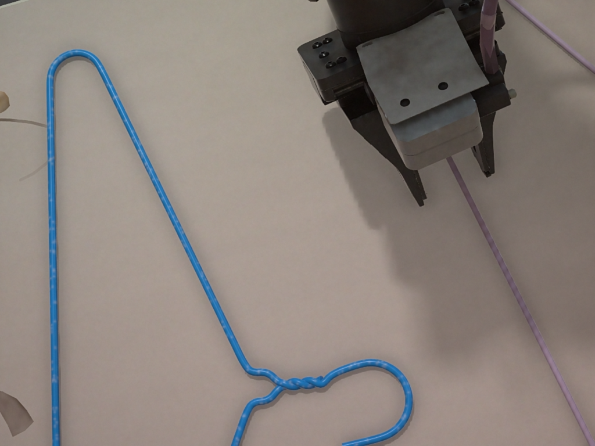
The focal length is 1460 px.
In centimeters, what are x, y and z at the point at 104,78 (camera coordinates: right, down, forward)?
(-11.3, -8.5, 85.3)

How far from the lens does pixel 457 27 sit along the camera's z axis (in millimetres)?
725

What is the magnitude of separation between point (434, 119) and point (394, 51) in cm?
5.1

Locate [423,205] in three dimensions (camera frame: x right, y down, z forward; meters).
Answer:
(0.070, -0.010, 0.808)

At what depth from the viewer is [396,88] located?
70.9 centimetres

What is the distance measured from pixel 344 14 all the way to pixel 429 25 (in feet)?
0.147

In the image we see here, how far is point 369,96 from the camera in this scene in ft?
2.475

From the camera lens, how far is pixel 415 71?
0.713 metres

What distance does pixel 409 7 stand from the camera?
740 millimetres

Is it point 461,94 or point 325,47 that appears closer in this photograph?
point 461,94

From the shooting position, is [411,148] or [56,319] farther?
[56,319]

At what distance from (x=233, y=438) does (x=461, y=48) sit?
246mm

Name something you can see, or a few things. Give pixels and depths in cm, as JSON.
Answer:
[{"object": "pale purple hanger", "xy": [467, 195], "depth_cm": 81.2}, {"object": "blue hanger", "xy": [53, 284], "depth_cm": 82.5}]

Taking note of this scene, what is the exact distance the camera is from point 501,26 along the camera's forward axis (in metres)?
0.747

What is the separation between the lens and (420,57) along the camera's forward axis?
0.718 metres

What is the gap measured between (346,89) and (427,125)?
71 mm

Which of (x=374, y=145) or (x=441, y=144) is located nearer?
(x=441, y=144)

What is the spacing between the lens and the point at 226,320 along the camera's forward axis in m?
0.810
